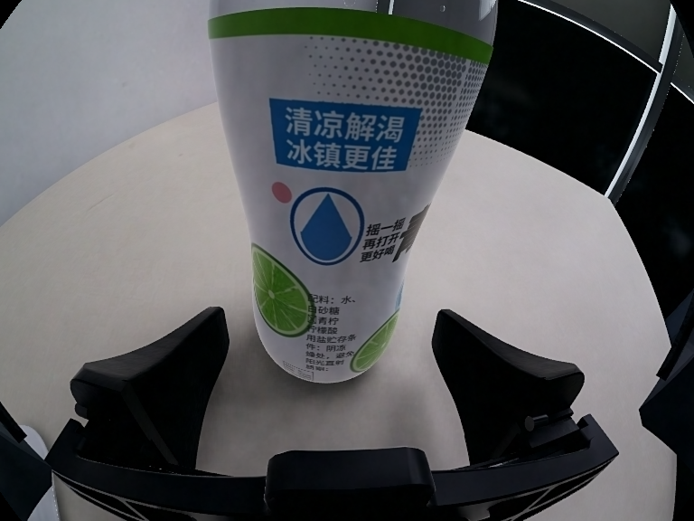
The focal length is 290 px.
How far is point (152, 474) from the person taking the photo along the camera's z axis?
0.035m

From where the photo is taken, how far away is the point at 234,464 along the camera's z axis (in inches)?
3.75

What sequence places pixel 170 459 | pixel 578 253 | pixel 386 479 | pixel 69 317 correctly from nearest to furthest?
1. pixel 386 479
2. pixel 170 459
3. pixel 69 317
4. pixel 578 253

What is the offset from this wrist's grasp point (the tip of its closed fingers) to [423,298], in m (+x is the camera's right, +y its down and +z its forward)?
(0.054, -0.006, 0.047)

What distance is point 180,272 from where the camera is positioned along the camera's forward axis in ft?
0.543

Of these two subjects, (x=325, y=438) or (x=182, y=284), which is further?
(x=182, y=284)

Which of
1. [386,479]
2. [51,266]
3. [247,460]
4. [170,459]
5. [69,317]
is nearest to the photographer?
[386,479]

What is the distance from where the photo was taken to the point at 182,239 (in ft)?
0.614

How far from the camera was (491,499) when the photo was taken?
0.033m

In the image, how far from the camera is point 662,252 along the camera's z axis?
70.5cm

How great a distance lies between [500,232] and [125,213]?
0.339 m

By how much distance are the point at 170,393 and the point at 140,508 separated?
0.038 metres

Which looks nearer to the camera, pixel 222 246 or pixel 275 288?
pixel 275 288

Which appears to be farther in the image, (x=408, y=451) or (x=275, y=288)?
(x=275, y=288)

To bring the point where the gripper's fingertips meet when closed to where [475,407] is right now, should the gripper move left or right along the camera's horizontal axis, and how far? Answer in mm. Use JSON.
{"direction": "right", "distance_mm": 53}

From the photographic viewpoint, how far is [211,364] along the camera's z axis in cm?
10.2

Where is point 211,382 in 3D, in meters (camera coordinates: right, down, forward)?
(-0.055, 0.049, 0.101)

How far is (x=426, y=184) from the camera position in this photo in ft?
0.200

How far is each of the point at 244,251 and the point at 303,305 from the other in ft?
0.379

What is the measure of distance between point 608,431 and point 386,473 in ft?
0.647

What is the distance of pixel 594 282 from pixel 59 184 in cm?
62.9

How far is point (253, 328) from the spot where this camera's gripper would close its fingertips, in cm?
4.9

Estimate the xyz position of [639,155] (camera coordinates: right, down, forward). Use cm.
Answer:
(103.7, -37.3, 58.7)

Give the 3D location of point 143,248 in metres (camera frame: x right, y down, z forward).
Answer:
(-0.152, -0.009, 0.176)

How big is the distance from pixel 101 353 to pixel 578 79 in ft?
4.052

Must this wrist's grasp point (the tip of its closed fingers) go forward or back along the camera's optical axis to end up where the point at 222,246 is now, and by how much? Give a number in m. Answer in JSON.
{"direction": "forward", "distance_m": 0.062}

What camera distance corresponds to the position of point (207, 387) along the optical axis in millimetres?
96
